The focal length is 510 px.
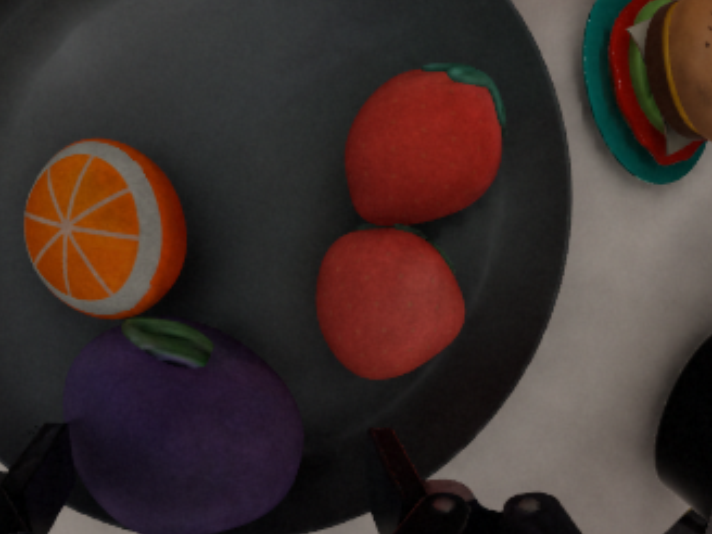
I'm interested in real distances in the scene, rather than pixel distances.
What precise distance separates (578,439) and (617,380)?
0.04 metres

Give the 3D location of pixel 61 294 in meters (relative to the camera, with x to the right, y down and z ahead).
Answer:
(-0.088, 0.011, 0.138)

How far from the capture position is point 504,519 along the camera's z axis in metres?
0.10

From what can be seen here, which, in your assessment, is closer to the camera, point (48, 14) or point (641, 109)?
point (48, 14)

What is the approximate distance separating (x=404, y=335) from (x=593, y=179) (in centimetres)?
13.4

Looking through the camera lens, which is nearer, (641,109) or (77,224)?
(77,224)

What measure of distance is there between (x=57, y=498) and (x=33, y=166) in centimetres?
11.7

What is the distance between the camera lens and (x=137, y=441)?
124 millimetres

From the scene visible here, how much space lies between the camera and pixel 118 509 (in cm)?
13.1

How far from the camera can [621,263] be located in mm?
237

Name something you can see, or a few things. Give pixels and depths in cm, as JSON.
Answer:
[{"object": "toy hamburger", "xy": [710, 72], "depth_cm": 16.1}, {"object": "red strawberry", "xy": [415, 129], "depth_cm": 14.5}, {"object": "purple plush fruit", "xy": [229, 459], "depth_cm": 12.7}, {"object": "orange", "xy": [133, 237], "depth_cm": 13.3}]

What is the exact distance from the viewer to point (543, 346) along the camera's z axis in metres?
0.23

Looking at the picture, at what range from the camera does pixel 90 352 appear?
0.447 feet

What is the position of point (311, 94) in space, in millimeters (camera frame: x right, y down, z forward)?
(-15, -62, 179)

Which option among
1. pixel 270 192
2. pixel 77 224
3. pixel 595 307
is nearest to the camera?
pixel 77 224

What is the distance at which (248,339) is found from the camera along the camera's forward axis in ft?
0.62

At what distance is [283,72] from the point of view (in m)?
0.17

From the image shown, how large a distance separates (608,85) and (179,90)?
0.633 ft
